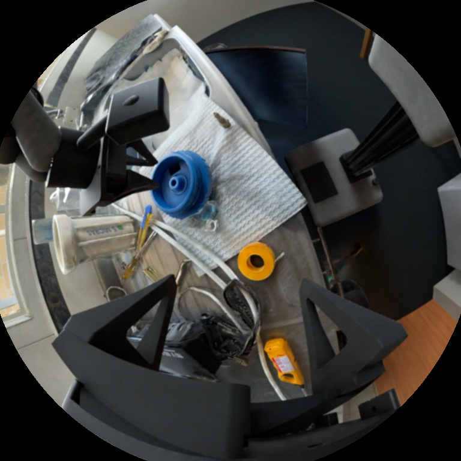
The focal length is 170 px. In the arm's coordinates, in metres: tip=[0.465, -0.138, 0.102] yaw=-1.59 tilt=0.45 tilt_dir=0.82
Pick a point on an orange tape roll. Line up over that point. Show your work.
Orange tape roll: at (256, 275)
Going straight down, the gripper lands at: (270, 244)
Offset right in the image ~ -0.015 m
Offset up in the image ~ -0.043 m
Image right, in the arm's axes = (cos(yaw), sin(yaw)) = (cos(-1.59), sin(-1.59)) = (-0.019, -1.000)
Image up, in the arm's axes = (-sin(yaw), cos(yaw)) = (1.000, -0.019)
Move = offset right * image right + offset up * image up = -0.015 * (-0.019, -1.000) + (-0.043) * (1.000, -0.019) = (-0.043, 0.016) m
Target = tip + move = (0.465, -0.138) + (-0.043, 0.016) = (0.422, -0.122) m
Distance to move = sqrt((-0.043)**2 + 0.016**2) = 0.046 m
Lined up to begin with (within 0.02 m)? 0.046 >= 0.02, so no
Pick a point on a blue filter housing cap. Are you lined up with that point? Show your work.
Blue filter housing cap: at (179, 184)
Going straight down, the gripper lands at: (270, 244)
Offset right in the image ~ -0.128 m
Offset up in the image ~ 0.085 m
Image right, in the arm's axes = (cos(yaw), sin(yaw)) = (cos(-1.59), sin(-1.59)) = (-0.019, -1.000)
Image up, in the arm's axes = (-sin(yaw), cos(yaw)) = (1.000, -0.019)
Move = offset right * image right + offset up * image up = -0.128 * (-0.019, -1.000) + 0.085 * (1.000, -0.019) = (0.087, 0.126) m
Target = tip + move = (0.465, -0.138) + (0.087, 0.126) = (0.552, -0.012) m
Distance to move = sqrt(0.087**2 + 0.126**2) = 0.153 m
Lined up (within 0.02 m)? 0.153 >= 0.02, so no
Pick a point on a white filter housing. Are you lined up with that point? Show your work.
White filter housing: at (71, 246)
Going straight down, the gripper lands at: (270, 244)
Offset right in the image ~ -0.281 m
Offset up in the image ~ -0.005 m
Image right, in the arm's axes = (cos(yaw), sin(yaw)) = (cos(-1.59), sin(-1.59)) = (-0.019, -1.000)
Image up, in the arm's axes = (-sin(yaw), cos(yaw)) = (1.000, -0.019)
Move = offset right * image right + offset up * image up = -0.281 * (-0.019, -1.000) + (-0.005) * (1.000, -0.019) = (0.000, 0.281) m
Target = tip + move = (0.465, -0.138) + (0.000, 0.281) = (0.465, 0.143) m
Distance to move = sqrt(0.000**2 + 0.281**2) = 0.281 m
Lined up (within 0.02 m)? 0.281 >= 0.02, so no
